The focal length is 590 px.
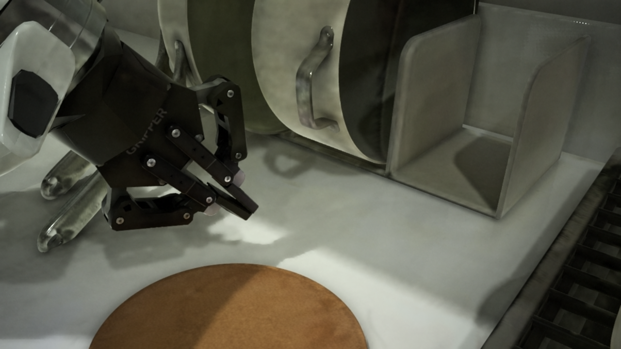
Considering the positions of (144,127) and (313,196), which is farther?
(313,196)

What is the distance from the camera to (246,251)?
502mm

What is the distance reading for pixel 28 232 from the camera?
0.516 metres

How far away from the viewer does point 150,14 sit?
106.2 centimetres

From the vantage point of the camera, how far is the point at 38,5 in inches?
11.53

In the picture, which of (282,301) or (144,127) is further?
(282,301)

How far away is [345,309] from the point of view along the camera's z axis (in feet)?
1.406

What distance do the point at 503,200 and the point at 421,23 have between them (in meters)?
0.284

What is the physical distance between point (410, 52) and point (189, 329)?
1.099ft

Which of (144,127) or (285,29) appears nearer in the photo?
(144,127)

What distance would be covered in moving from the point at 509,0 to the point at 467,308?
417mm

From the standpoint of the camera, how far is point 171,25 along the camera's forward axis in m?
0.573

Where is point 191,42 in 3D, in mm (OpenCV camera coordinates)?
(-131, -145, 645)

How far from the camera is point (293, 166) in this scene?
64.8cm

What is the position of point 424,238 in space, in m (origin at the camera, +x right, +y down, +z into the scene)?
(0.103, 0.058, 0.531)

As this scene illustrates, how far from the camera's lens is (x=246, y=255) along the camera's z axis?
0.497 meters

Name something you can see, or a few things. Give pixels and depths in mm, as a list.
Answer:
- pan handle [63, 174]: 570 mm
- pan rack [426, 69]: 613 mm
- hob grate [521, 323]: 367 mm

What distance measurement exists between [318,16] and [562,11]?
32.7cm
